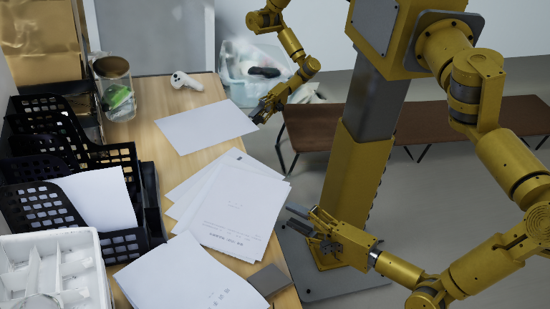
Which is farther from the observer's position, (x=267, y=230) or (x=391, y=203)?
(x=391, y=203)

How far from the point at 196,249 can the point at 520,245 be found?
70.3 cm

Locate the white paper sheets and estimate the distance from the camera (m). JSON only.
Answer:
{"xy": [246, 229], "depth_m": 1.151}

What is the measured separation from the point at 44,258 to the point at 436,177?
2.174 m

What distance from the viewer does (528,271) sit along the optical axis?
2053mm

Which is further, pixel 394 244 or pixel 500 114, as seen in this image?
pixel 500 114

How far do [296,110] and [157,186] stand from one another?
4.420ft

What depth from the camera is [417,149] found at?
2.686 m

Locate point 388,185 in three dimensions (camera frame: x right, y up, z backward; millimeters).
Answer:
(632, -173, -2413)

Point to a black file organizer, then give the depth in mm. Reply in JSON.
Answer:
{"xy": [147, 204], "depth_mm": 1179}

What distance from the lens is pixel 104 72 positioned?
1.333 m

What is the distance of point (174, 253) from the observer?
1.042 meters

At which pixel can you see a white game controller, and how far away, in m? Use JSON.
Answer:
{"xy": [177, 83], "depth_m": 1.609}

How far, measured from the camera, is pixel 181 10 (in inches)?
99.06

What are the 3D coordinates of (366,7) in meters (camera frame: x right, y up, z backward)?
(0.267, 0.430, -1.267)

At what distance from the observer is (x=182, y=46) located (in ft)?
8.628

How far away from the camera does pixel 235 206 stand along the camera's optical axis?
1.210 meters

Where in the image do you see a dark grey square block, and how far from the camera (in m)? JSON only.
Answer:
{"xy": [272, 280], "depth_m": 1.027}

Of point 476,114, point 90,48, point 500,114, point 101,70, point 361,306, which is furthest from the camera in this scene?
point 500,114

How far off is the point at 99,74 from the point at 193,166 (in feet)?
1.334

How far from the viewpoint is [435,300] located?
0.777m
